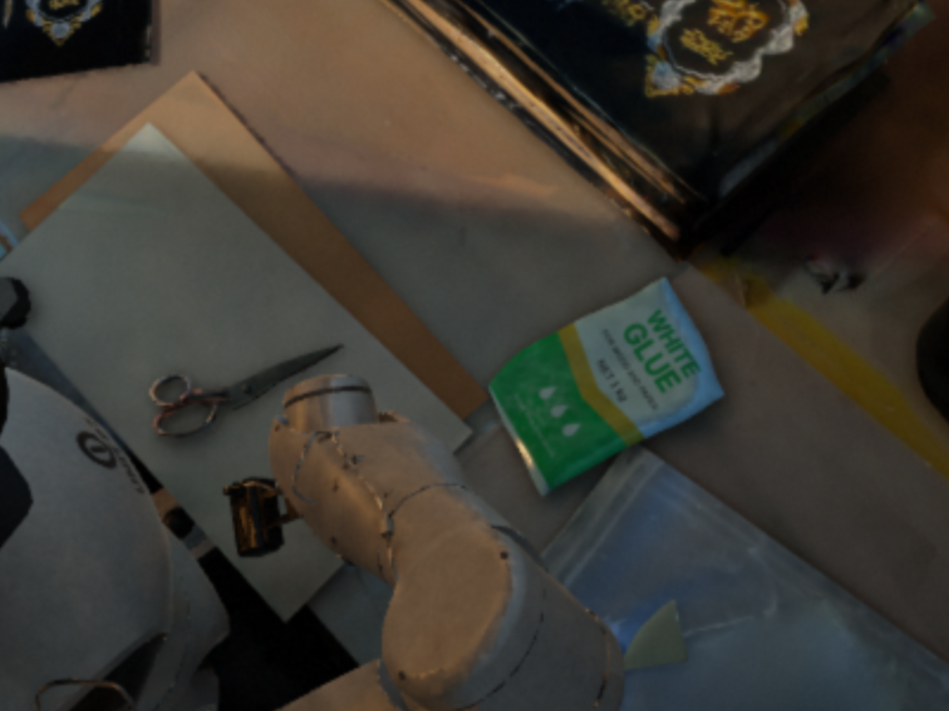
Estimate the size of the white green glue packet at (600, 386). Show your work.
True span: about 21.5 cm
Edges: (510, 435), (699, 333)
Span in pixels = sqrt((699 - 510)^2 + (435 - 333)^2) = 215 px
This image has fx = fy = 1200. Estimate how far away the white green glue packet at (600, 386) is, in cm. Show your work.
Depth = focal length * true span / span in pixels = 1200 * 21.5 / 215 = 120.0 cm
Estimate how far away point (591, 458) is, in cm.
117.5
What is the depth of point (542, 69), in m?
1.19
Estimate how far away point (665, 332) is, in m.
1.20
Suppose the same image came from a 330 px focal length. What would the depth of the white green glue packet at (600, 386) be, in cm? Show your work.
Depth = focal length * true span / span in pixels = 330 * 21.5 / 215 = 33.0 cm
